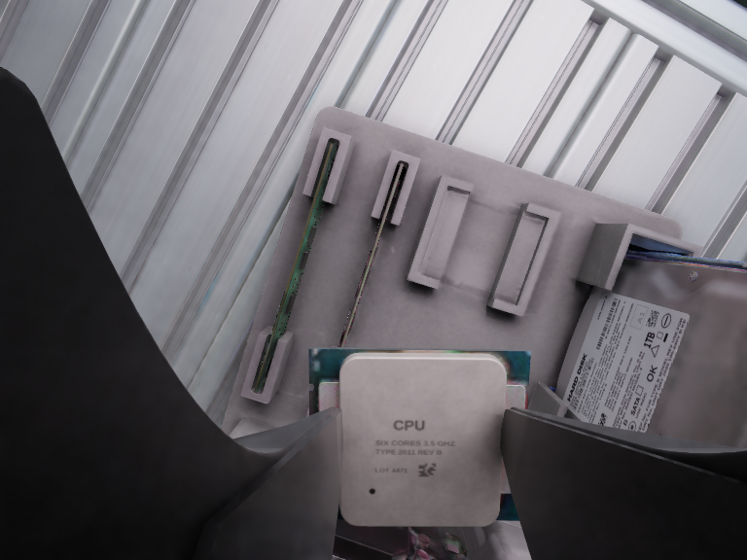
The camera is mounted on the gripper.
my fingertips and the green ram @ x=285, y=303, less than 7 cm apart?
no
